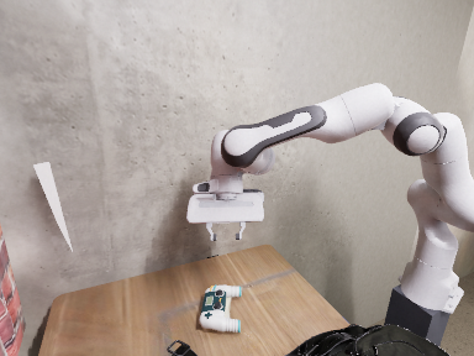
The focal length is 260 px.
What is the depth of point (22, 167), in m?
0.677
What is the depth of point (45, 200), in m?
0.720
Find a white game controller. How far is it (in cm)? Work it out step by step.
Pixel: (210, 307)
Edges: (219, 331), (221, 285)
Size in the image = √((221 − 219)² + (331 − 285)²) = 46 px
Actual size ≈ 13.5 cm
Depth = focal length × actual size / size in the image = 260 × 13.5 / 46 = 76.3 cm
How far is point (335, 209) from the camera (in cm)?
131.2
